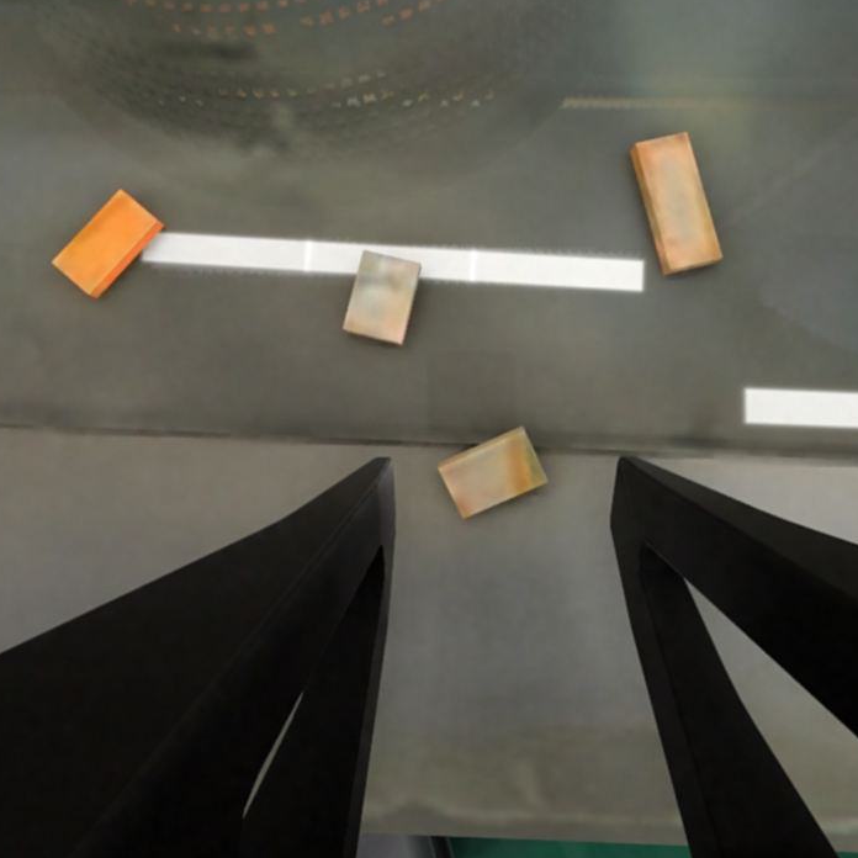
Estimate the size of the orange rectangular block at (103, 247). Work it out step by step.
Physical size ~ 2.1 cm
Edges: (73, 281), (141, 207)
Size in pixels = sqrt((141 - 73)**2 + (281 - 207)**2) = 100 px
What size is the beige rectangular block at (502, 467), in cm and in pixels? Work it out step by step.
Physical size ~ 1.9 cm
Edges: (449, 491), (535, 453)
Size in pixels = sqrt((535 - 449)**2 + (491 - 453)**2) = 94 px
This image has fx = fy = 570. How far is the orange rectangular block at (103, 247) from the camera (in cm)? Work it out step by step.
Depth = focal length * physical size / size in pixels = 570 * 2.1 / 100 = 12.0 cm
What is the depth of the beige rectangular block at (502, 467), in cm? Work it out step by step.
Depth = focal length * physical size / size in pixels = 570 * 1.9 / 94 = 11.5 cm
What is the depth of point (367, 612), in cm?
7.7
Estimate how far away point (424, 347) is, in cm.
12.0
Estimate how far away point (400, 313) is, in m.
0.117
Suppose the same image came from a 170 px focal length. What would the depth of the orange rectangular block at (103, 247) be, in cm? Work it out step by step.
Depth = focal length * physical size / size in pixels = 170 * 2.1 / 100 = 3.6 cm
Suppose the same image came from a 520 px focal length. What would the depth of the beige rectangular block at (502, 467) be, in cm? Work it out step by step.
Depth = focal length * physical size / size in pixels = 520 * 1.9 / 94 = 10.5 cm
